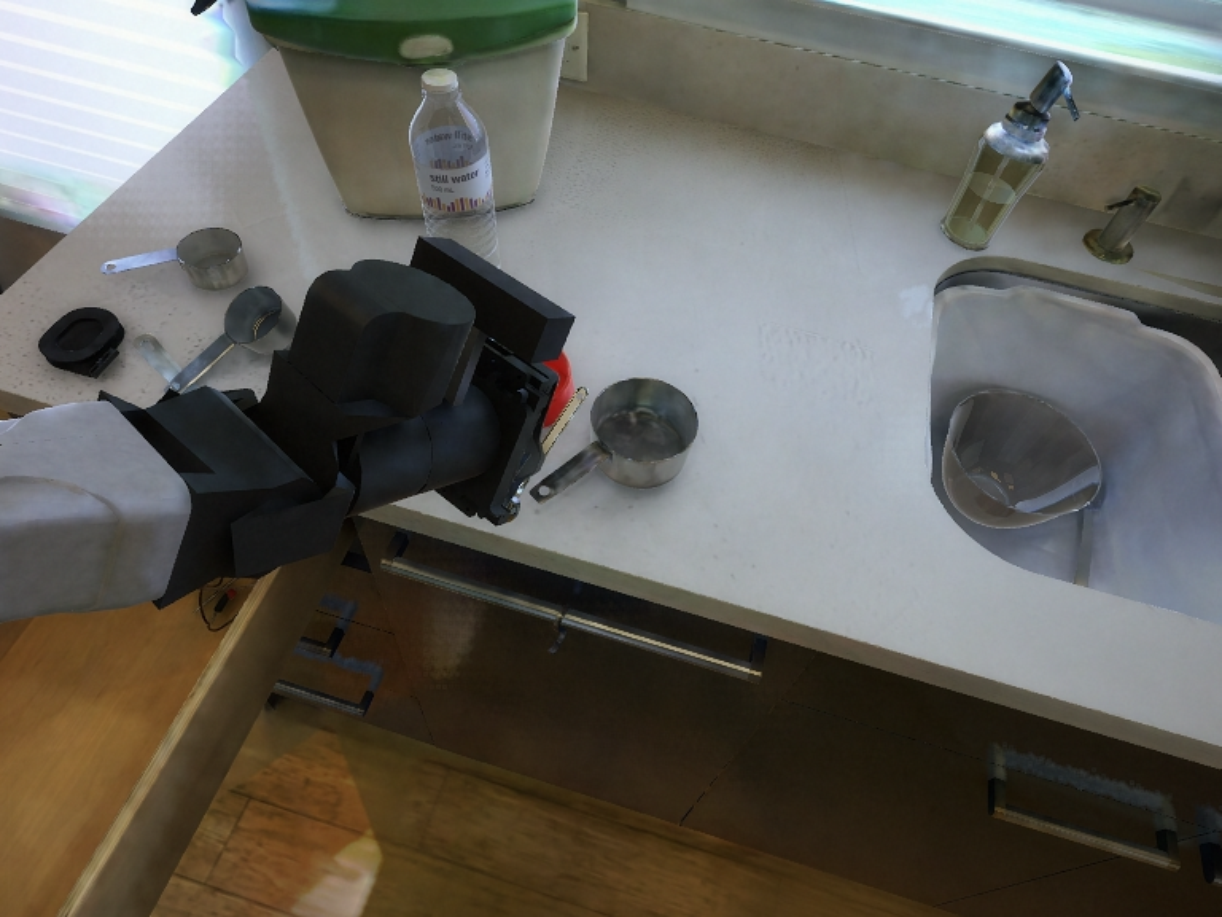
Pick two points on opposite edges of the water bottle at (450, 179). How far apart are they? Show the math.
True size ≈ 6.3 cm
Edges: (417, 183), (491, 175)
Apparent size = √((491 - 417)² + (183 - 175)²) = 74 px
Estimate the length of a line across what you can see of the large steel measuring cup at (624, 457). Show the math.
True size ≈ 7.2 cm
Edges: (590, 433), (663, 484)
Apparent size = √((663 - 590)² + (484 - 433)²) = 89 px
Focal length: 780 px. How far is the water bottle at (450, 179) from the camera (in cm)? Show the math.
Depth = focal length × true size / apparent size = 780 × 6.3 / 74 = 66.4 cm
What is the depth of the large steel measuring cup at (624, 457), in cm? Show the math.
Depth = focal length × true size / apparent size = 780 × 7.2 / 89 = 63.1 cm
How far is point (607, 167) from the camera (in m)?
0.886
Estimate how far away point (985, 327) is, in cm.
88.2
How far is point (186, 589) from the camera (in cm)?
30.5
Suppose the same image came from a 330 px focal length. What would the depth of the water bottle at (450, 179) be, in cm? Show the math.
Depth = focal length × true size / apparent size = 330 × 6.3 / 74 = 28.1 cm
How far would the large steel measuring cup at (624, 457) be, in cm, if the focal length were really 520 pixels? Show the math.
Depth = focal length × true size / apparent size = 520 × 7.2 / 89 = 42.1 cm
